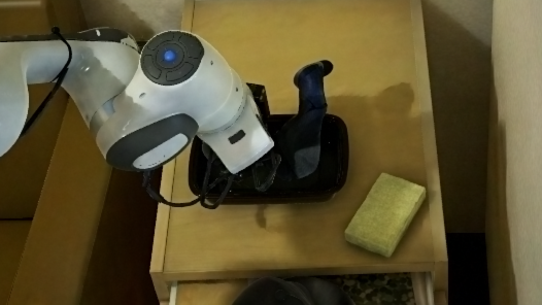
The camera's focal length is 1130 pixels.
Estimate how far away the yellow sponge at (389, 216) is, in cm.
150.7
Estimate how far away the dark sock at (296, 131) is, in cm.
152.9
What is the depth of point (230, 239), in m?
1.53
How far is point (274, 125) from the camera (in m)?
1.63
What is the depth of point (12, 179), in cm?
195.6
